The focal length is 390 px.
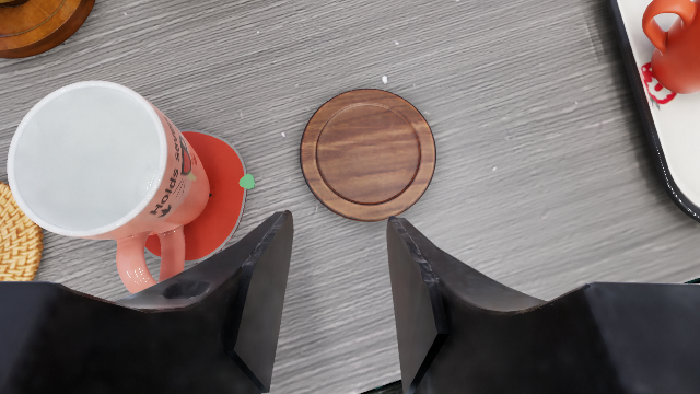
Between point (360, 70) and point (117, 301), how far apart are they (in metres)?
0.237

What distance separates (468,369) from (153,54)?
0.292 metres

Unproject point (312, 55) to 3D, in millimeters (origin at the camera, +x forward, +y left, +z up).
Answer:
(274, 27, 100)

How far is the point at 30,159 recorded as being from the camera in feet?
0.575

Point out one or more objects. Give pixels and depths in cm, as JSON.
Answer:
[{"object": "dark walnut wood coaster", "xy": [343, 155], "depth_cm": 25.4}, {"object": "pink cup", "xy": [82, 182], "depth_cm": 20.5}]

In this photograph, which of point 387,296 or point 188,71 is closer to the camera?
point 387,296

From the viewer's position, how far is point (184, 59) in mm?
273

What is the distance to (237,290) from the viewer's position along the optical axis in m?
0.086

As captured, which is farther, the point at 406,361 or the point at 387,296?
the point at 387,296

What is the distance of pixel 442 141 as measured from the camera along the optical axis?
264 millimetres

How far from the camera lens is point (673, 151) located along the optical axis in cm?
26.0

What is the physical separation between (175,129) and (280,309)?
0.108 metres

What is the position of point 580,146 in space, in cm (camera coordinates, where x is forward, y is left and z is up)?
(26.4, -15.7, 3.5)

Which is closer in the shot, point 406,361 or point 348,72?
point 406,361

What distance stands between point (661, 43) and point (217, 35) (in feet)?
0.969

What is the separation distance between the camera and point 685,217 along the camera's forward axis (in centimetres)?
25.7

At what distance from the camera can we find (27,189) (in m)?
0.170

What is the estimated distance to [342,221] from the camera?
0.834ft
